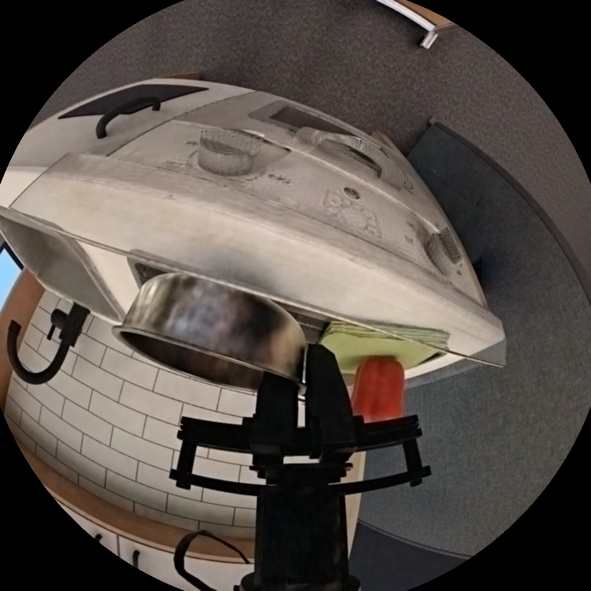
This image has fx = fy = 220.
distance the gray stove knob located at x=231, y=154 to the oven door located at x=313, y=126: 21.7 cm.
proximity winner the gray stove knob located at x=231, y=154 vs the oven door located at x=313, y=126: The gray stove knob.
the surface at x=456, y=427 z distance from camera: 26.1 cm.
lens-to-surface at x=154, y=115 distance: 13.0 cm.
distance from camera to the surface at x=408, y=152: 55.4 cm.
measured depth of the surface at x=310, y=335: 16.1 cm.
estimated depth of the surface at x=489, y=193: 28.0 cm.
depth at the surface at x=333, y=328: 13.7 cm.
